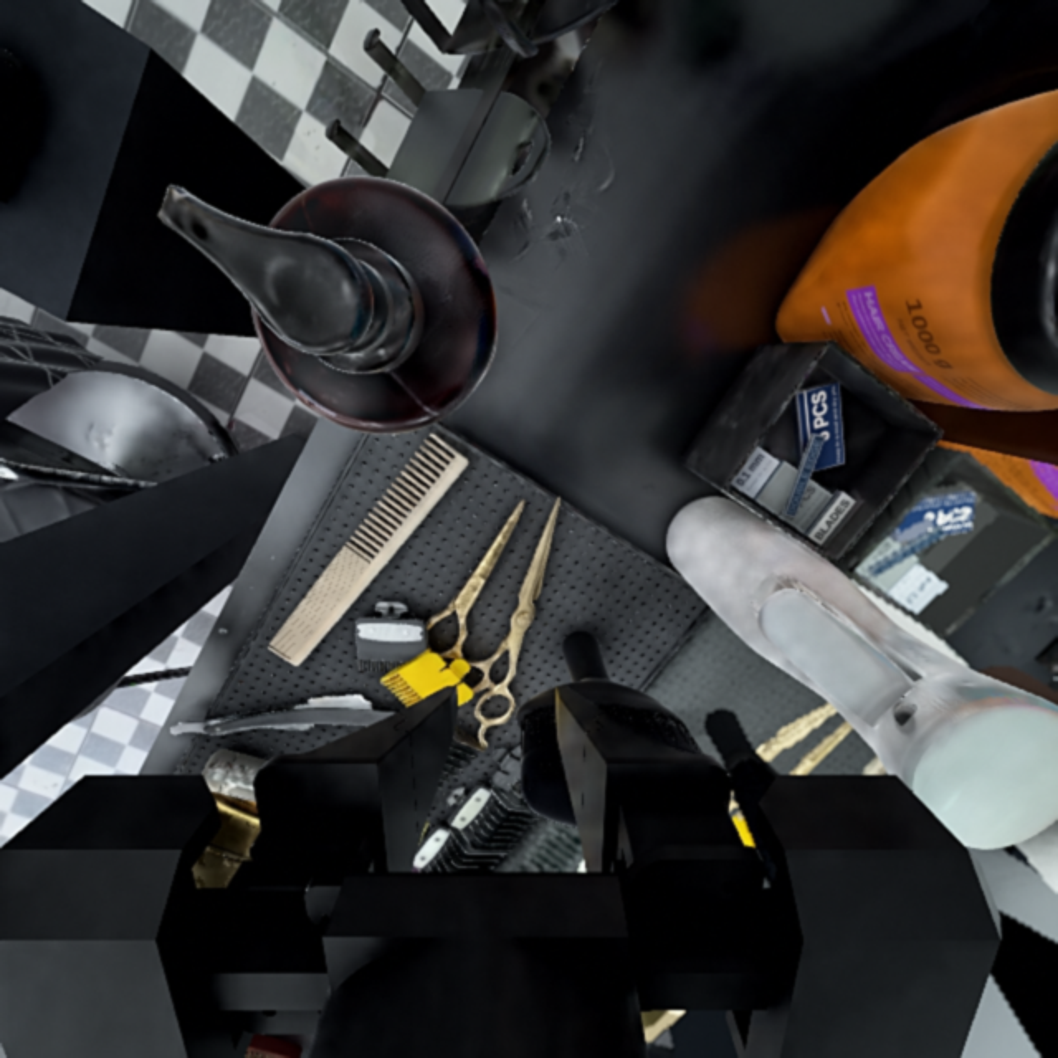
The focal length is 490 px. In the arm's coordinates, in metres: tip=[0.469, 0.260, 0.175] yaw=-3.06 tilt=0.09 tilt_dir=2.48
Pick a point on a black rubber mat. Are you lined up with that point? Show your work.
Black rubber mat: at (481, 508)
Where the gripper would land: (501, 553)
Error right in the image ≈ -0.012 m
Error up in the image ≈ 0.030 m
Image right, in the arm's axes = (cos(yaw), sin(yaw)) = (cos(-3.06), sin(-3.06)) = (-0.997, -0.082)
Image up, in the arm's axes = (-sin(yaw), cos(yaw)) = (0.082, -0.997)
Move = error right × image right + error up × image up = -0.012 × (-0.997, -0.082) + 0.030 × (0.082, -0.997) = (0.014, -0.029) m
Target = tip + move = (0.469, 0.260) + (0.014, -0.029) = (0.483, 0.231) m
Length of the move = √(0.014² + (-0.029)²) = 0.032 m
Lined up (within 0.02 m)? 0.032 ≥ 0.02, so no
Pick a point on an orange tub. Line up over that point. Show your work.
Orange tub: at (891, 285)
Where the gripper would land: (501, 553)
Error right in the image ≈ 0.148 m
Error up in the image ≈ 0.144 m
Image right, in the arm's axes = (cos(yaw), sin(yaw)) = (cos(-3.06), sin(-3.06)) = (-0.997, -0.082)
Image up, in the arm's axes = (-sin(yaw), cos(yaw)) = (0.082, -0.997)
Move = error right × image right + error up × image up = 0.148 × (-0.997, -0.082) + 0.144 × (0.082, -0.997) = (-0.136, -0.156) m
Target = tip + move = (0.469, 0.260) + (-0.136, -0.156) = (0.333, 0.104) m
Length of the move = √((-0.136)² + (-0.156)²) = 0.207 m
Lined up to begin with (within 0.02 m)? 0.207 ≥ 0.02, so no
